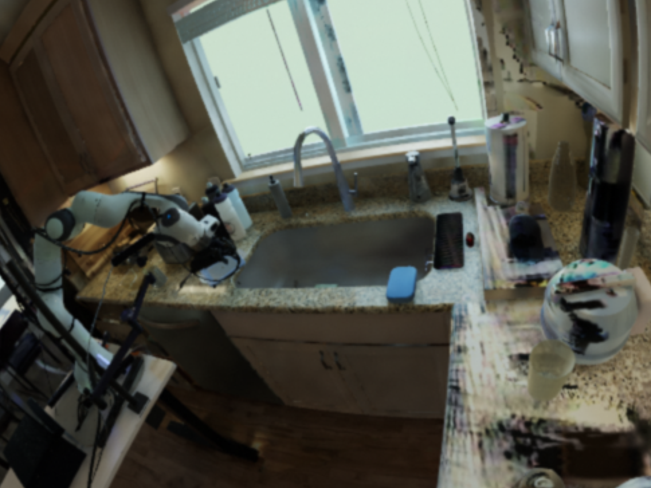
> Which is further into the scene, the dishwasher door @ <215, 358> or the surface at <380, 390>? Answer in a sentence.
The farther one is the dishwasher door @ <215, 358>.
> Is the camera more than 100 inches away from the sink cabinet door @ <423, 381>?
no
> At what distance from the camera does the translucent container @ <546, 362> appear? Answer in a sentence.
It's roughly 23 inches from the lens.
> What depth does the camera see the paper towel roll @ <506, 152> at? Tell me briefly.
Approximately 39 inches.
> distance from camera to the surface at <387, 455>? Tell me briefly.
Around 55 inches.
